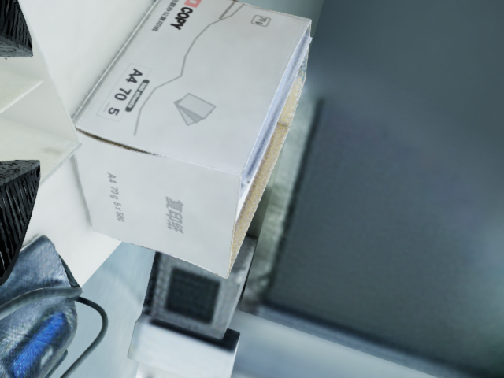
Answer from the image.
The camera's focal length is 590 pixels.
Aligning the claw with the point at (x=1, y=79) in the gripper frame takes 5 inches to the left and 1 inch up.
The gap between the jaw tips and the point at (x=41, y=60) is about 10 inches.
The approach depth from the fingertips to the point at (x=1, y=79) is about 9 inches.
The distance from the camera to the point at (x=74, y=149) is 18 inches.
